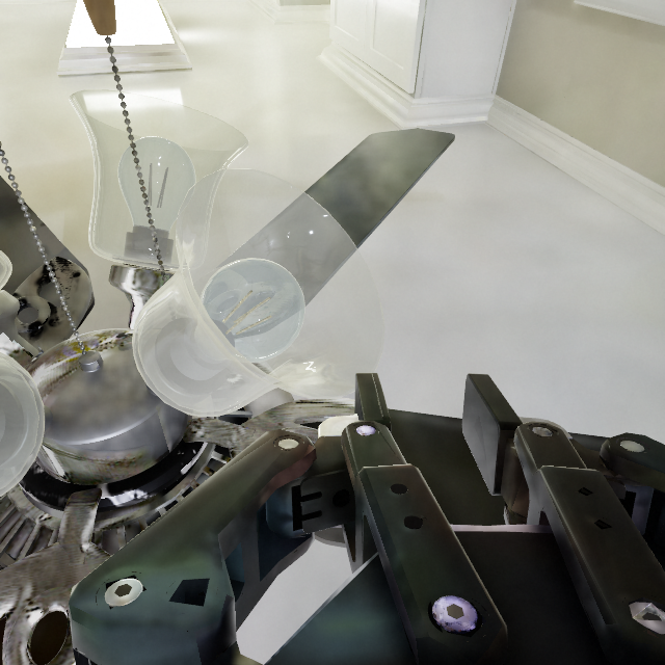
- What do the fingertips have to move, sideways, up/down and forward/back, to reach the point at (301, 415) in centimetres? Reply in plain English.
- The fingertips need to go 5.4 cm left, 10.5 cm down and 19.5 cm forward.
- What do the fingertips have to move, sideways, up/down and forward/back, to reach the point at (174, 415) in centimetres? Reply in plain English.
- The fingertips need to go 14.3 cm left, 9.1 cm down and 16.7 cm forward.
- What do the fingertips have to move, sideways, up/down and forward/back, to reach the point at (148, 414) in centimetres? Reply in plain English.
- The fingertips need to go 15.1 cm left, 7.8 cm down and 14.2 cm forward.
